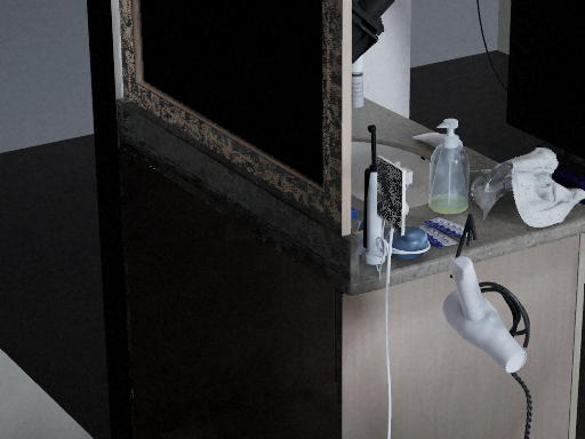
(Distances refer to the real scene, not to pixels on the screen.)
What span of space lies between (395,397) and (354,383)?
106 mm

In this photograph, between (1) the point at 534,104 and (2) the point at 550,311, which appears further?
(2) the point at 550,311

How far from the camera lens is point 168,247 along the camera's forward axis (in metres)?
3.979

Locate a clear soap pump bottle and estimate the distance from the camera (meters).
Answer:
(448, 170), 3.369 meters

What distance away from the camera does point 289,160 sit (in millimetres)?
3230

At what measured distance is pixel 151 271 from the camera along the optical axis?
13.046 ft

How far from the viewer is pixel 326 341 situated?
4.312 meters

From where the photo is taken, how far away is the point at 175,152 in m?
3.612

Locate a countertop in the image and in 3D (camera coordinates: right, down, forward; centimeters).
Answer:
(345,258), at (9.2, 6.8, 312.0)

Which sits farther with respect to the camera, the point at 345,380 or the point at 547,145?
the point at 547,145

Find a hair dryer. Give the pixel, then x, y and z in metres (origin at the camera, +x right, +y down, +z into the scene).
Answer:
[469,302], at (0.282, 0.132, 2.871)

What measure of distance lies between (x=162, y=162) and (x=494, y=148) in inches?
32.42

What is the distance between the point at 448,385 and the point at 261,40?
2.416ft

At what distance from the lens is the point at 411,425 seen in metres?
3.352

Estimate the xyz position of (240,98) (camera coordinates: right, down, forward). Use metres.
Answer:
(-0.097, -0.224, 3.342)

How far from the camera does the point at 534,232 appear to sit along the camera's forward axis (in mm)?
3325

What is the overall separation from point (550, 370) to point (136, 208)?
3.230 feet

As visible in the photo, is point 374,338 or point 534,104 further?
point 374,338

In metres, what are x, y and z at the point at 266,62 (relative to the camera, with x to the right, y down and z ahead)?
(-0.046, -0.282, 3.225)

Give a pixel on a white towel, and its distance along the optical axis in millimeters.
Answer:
(554, 205), 3366 millimeters

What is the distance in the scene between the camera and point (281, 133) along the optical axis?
323.4cm
